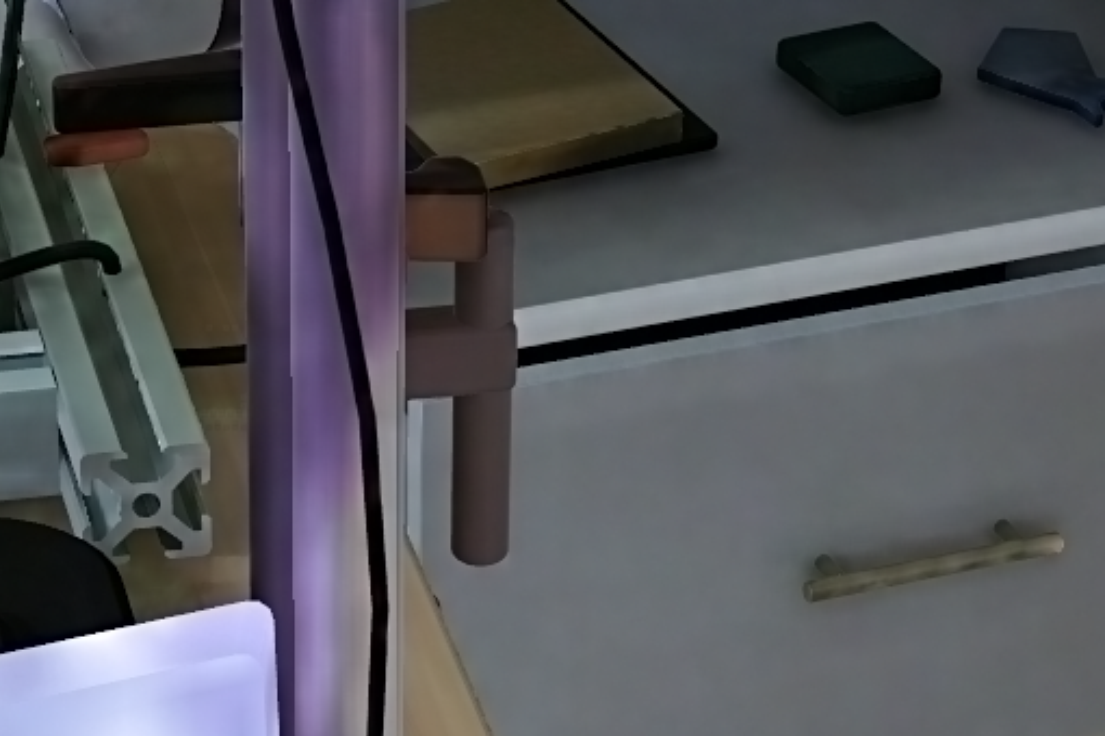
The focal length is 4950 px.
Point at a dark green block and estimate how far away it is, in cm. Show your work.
Location: (830, 72)
Edges: (795, 81), (920, 56)
Size in the image = √((920 − 795)² + (81 − 56)²) = 127 px
Real size ≈ 6.4 cm
Depth = focal length × real size / size in the image = 4950 × 6.4 / 127 = 249.4 cm
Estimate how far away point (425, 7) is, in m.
2.488
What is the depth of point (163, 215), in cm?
164.3
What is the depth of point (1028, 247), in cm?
236.1
